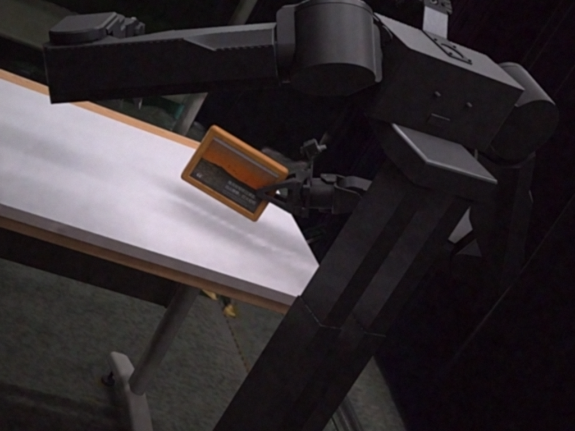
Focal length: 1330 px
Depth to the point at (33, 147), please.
2.42m
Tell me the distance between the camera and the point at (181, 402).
3.39m
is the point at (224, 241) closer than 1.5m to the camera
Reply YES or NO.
NO
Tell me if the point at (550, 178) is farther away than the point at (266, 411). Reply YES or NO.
YES
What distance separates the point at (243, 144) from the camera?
2.51m
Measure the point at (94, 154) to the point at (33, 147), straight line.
0.15m
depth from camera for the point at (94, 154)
2.53m
